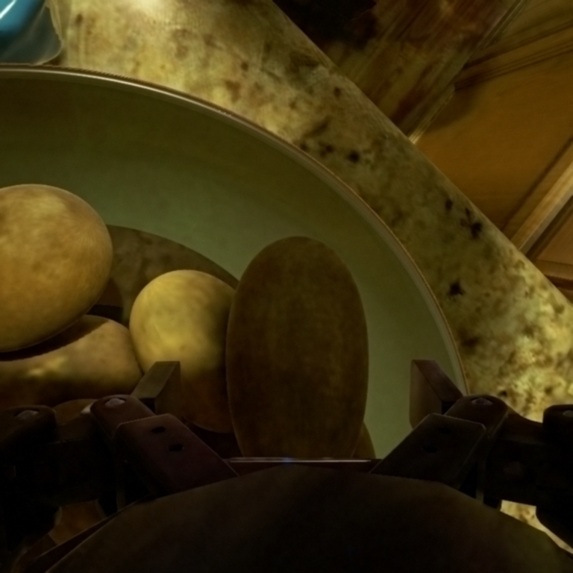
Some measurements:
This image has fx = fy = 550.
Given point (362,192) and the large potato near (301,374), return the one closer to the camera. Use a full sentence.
Looking at point (362,192) and the large potato near (301,374), what sits nearer the lens is the large potato near (301,374).

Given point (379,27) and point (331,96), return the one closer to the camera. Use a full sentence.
Looking at point (379,27) and point (331,96), what sits nearer the lens is point (331,96).

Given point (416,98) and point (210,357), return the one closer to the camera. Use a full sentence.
Looking at point (416,98) and point (210,357), what sits nearer the lens is point (210,357).

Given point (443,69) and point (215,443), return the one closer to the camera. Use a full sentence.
Looking at point (443,69) and point (215,443), what sits nearer the lens is point (215,443).

